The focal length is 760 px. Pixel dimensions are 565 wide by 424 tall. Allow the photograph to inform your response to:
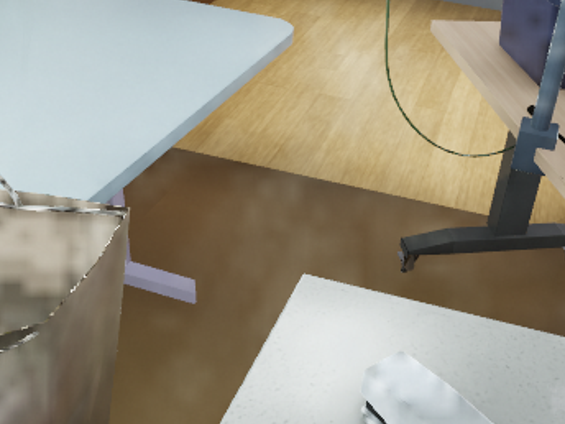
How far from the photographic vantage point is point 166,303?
2.11 m

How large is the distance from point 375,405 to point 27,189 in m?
0.77

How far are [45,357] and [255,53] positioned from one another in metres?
1.26

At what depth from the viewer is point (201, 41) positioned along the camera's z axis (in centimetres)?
170.1

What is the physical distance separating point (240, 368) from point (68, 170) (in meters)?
0.85

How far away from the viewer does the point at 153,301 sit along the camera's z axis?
2111mm

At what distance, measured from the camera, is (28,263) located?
653mm

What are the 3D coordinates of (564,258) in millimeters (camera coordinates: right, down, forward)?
(896, 149, 2353)

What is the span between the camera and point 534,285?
223.1 cm

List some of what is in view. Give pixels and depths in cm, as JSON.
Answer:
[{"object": "white stapler", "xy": [395, 393], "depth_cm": 53.3}]

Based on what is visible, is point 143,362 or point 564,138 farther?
point 143,362

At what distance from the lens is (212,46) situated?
1.68 meters

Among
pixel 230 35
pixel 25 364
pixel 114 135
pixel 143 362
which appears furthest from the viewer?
pixel 143 362

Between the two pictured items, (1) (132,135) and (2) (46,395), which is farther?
(1) (132,135)

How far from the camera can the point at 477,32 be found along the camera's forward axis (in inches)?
71.88

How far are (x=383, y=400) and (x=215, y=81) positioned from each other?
107.7cm

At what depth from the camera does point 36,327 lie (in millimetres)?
467

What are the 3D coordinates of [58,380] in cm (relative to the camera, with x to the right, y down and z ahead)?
(-14.7, 11.1, 52.2)
